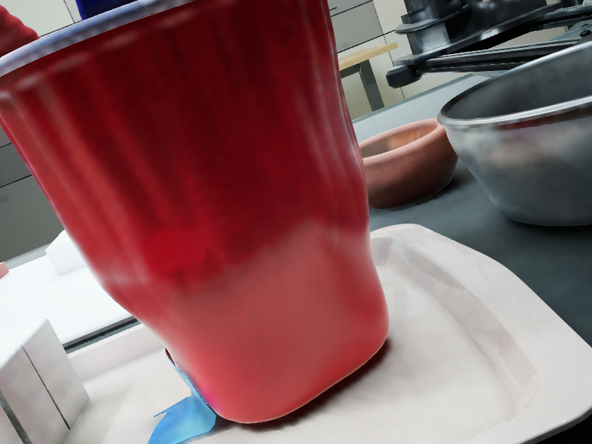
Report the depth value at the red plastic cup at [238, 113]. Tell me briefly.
0.131 meters or so.

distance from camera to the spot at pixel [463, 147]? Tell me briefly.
About 0.228 meters.

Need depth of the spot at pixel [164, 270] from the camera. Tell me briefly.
Depth: 0.142 meters.

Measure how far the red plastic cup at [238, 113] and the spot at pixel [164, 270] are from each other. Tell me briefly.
Roughly 0.042 meters in a straight line.

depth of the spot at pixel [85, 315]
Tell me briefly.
Approximately 0.322 meters.

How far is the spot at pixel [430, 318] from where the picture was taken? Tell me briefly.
0.188 meters, roughly.

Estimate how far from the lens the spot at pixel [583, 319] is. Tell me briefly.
Approximately 0.163 meters.

